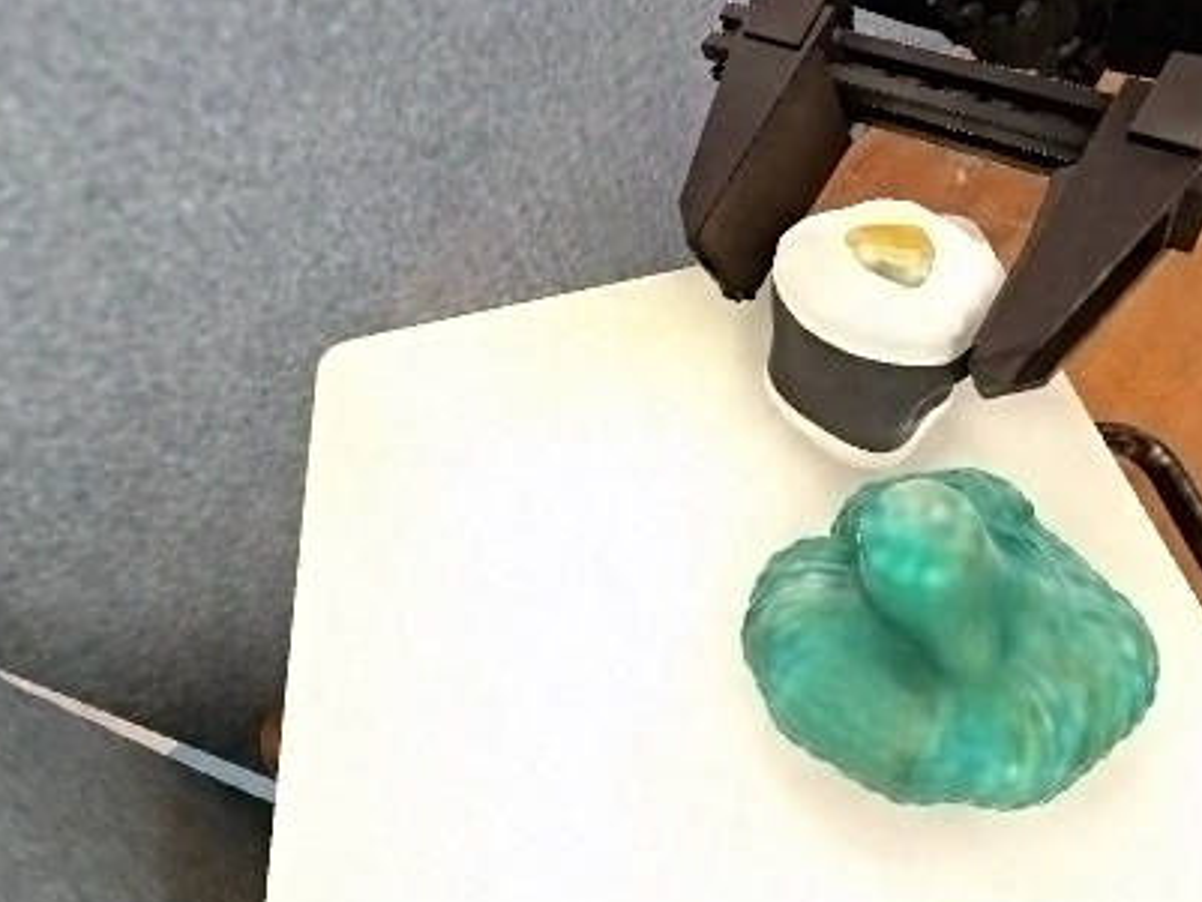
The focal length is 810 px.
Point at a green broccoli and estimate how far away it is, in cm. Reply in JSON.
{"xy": [945, 705], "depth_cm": 10.2}
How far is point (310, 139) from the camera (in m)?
0.180
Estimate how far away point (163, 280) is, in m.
0.172
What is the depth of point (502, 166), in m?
0.225
